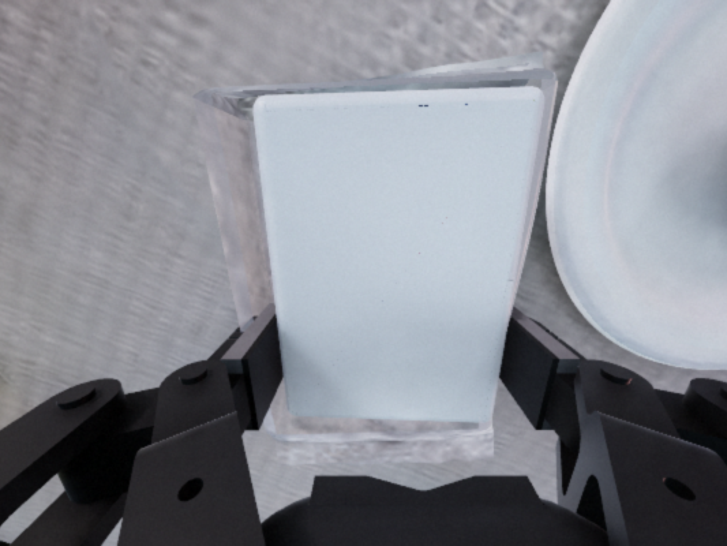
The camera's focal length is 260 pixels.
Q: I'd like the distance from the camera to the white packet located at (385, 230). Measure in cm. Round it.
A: 7
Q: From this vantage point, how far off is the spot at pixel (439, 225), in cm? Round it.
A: 7
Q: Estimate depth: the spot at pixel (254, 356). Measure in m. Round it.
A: 0.07
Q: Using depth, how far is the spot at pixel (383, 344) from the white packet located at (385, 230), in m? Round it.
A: 0.04
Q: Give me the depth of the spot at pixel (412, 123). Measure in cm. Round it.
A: 6
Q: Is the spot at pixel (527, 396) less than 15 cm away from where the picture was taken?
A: Yes
